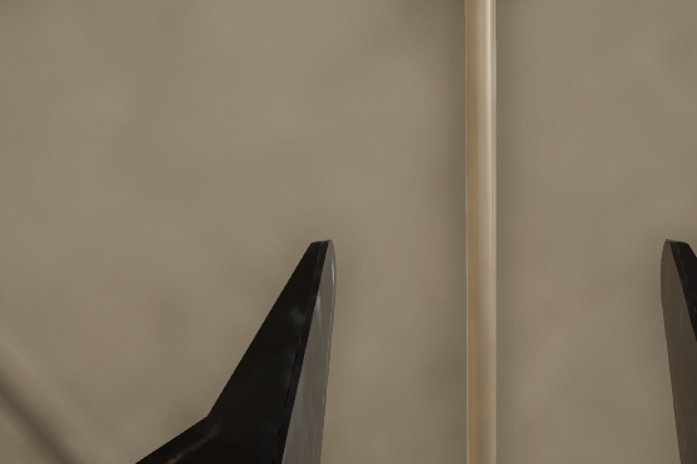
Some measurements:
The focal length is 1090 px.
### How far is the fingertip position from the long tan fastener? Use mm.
15 millimetres

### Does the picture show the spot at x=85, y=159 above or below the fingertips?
Above

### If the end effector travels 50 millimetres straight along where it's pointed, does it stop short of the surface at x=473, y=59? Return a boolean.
False

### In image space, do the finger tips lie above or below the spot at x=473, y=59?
Below

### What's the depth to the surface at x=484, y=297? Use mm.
132 millimetres

